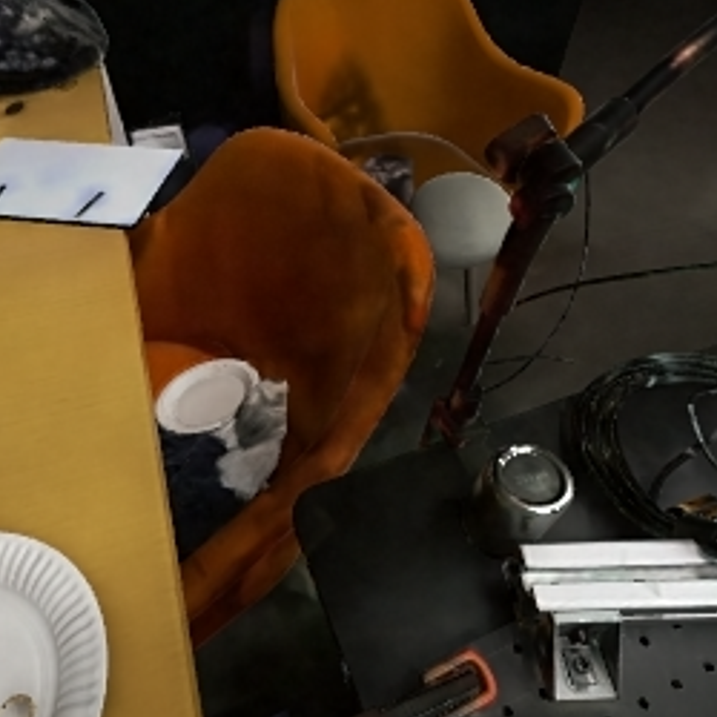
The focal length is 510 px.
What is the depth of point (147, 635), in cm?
33.6
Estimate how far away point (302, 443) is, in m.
0.862
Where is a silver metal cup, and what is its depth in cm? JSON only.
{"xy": [534, 488], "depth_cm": 32.0}
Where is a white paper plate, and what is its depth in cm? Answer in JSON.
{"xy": [58, 661], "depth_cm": 32.3}
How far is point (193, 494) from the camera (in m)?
0.593
